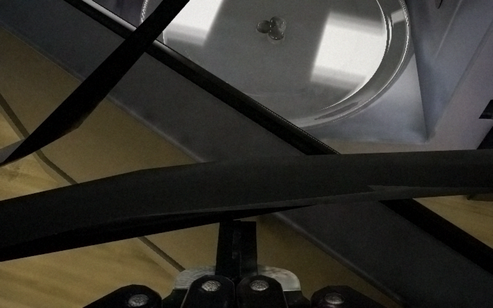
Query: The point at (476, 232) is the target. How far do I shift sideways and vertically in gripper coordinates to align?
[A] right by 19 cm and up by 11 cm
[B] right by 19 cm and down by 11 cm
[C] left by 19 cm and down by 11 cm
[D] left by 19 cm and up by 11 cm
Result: [B] right by 19 cm and down by 11 cm
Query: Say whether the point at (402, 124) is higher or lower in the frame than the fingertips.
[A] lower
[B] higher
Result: [B] higher
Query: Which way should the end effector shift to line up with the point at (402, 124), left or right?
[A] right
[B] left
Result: [A] right
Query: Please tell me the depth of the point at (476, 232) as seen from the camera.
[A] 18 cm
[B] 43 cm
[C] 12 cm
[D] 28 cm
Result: [B] 43 cm
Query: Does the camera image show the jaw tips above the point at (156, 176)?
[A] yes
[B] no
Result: [B] no
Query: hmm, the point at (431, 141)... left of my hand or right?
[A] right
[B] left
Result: [A] right
